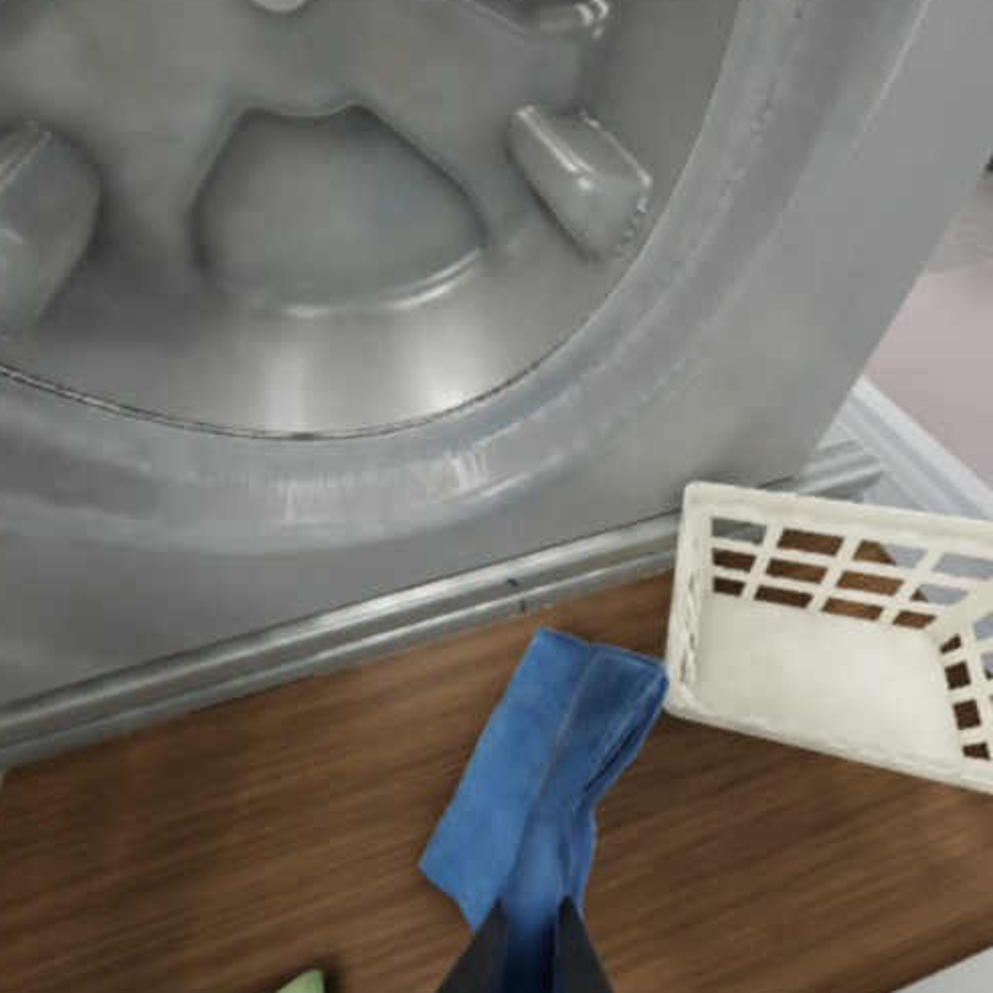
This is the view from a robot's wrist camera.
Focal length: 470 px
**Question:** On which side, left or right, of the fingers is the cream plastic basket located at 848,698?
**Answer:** Hmm, right.

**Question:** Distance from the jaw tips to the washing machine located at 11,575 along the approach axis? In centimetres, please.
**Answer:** It's 6.4 centimetres.

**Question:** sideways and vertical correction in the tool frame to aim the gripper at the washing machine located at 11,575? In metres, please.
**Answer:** Go 0.158 metres left and 0.043 metres up.

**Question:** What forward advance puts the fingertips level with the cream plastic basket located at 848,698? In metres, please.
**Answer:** Around 0.109 metres forward.

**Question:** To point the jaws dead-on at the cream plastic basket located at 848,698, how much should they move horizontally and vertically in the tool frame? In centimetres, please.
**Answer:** Move 13.5 centimetres right and 4.0 centimetres down.

